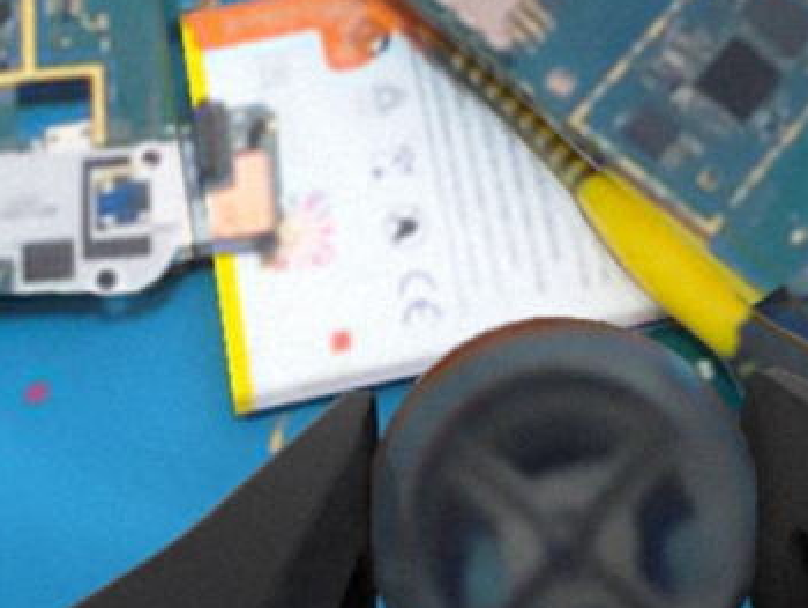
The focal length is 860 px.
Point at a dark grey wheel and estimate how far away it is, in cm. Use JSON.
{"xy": [541, 572], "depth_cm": 7.6}
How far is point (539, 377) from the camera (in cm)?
7.6
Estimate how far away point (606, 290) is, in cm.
13.3
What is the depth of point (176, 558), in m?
0.045
